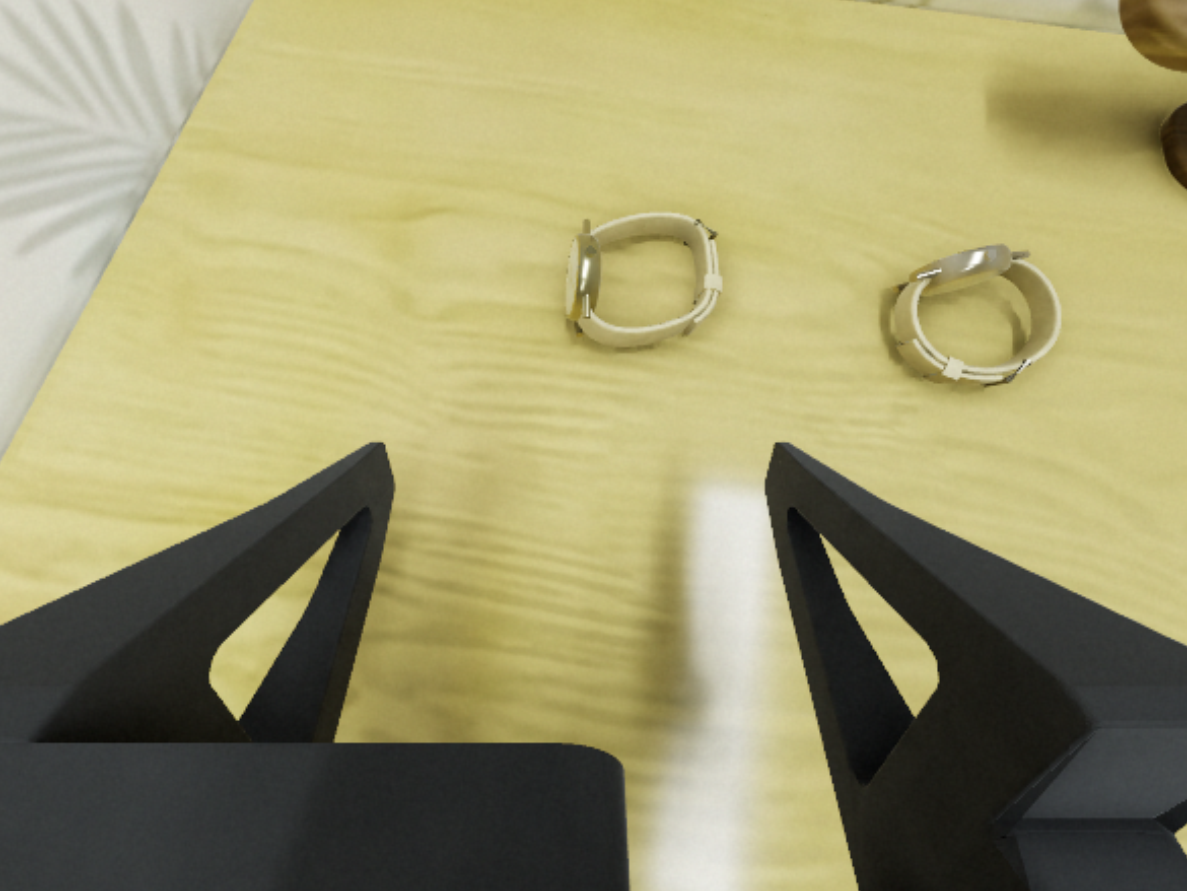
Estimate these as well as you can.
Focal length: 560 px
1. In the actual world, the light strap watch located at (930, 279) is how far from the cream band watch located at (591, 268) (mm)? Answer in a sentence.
The distance is about 122 mm.
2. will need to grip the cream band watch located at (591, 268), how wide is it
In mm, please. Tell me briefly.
About 59 mm across.
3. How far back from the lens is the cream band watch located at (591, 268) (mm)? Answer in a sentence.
It's 194 mm away.
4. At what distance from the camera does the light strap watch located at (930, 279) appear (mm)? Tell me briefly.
About 201 mm.
